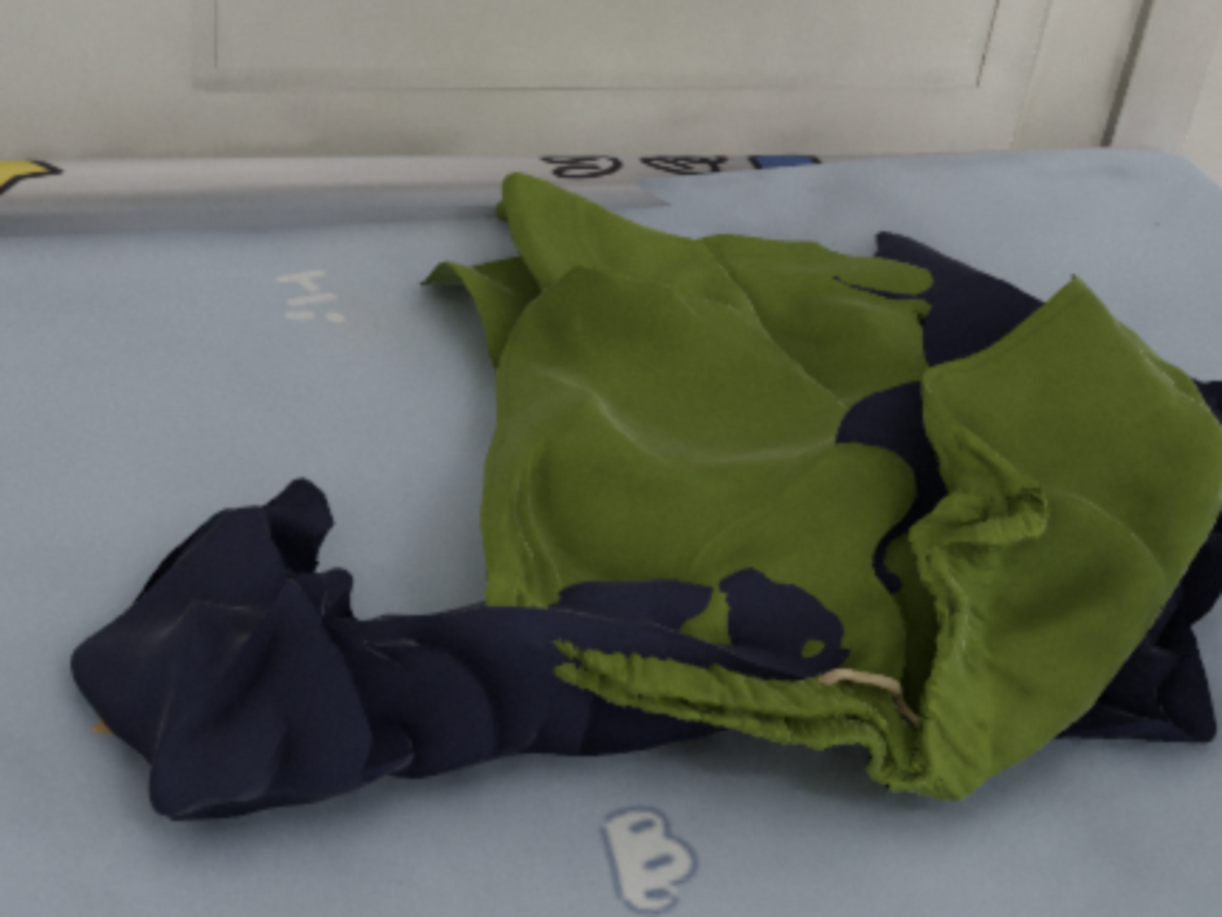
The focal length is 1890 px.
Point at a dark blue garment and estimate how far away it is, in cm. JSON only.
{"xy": [221, 726], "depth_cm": 66.3}
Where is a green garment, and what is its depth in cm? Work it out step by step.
Location: (1048, 523)
Opposite edges: (491, 442), (1184, 570)
Apparent size = √((1184 - 491)² + (570 - 442)²) = 705 px
Physical size ≈ 30.0 cm
Distance from the camera = focal length × physical size / apparent size = 1890 × 30.0 / 705 = 80.4 cm
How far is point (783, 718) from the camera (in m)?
0.706
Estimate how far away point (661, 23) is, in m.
1.131
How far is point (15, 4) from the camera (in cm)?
99.1
